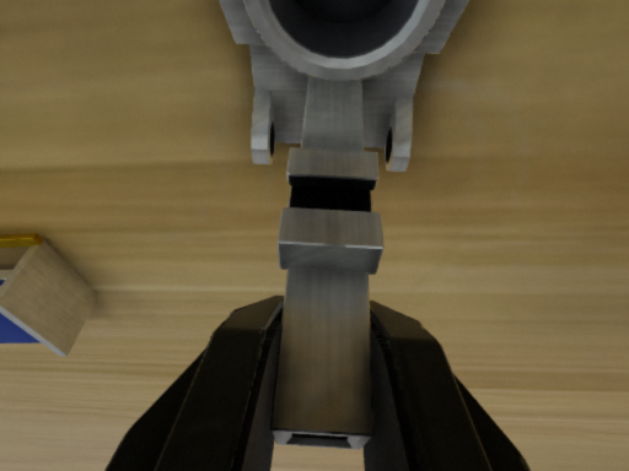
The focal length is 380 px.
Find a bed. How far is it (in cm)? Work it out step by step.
Position in the image: (50, 291)
Endpoints: (49, 246), (49, 349)
Size in pixels = 349 − 246 = 103 px
Actual size ≈ 5.3 cm
Depth = focal length × actual size ÷ size in pixels = 380 × 5.3 ÷ 103 = 19.6 cm
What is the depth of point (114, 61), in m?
0.124
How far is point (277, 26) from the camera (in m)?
0.080
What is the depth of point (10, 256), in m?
0.206
